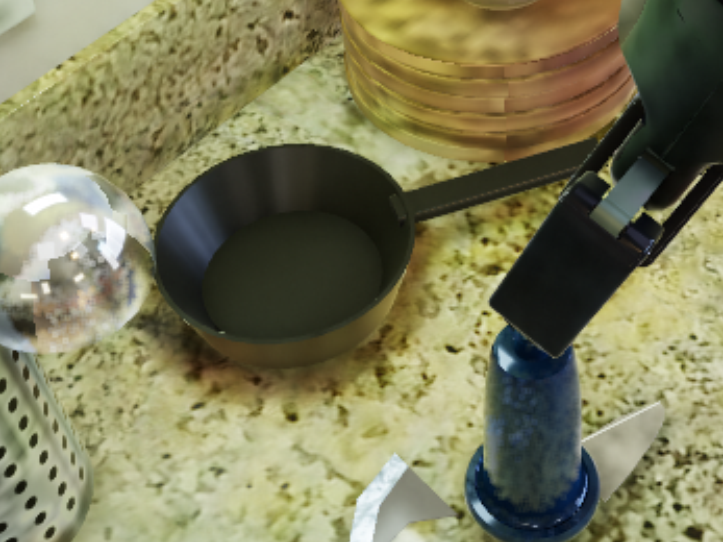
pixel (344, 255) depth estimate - 0.711 m
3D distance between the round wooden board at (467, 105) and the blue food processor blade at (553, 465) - 0.258 m
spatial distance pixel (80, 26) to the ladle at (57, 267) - 0.292 m
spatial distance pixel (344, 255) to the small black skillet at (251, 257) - 0.054 m
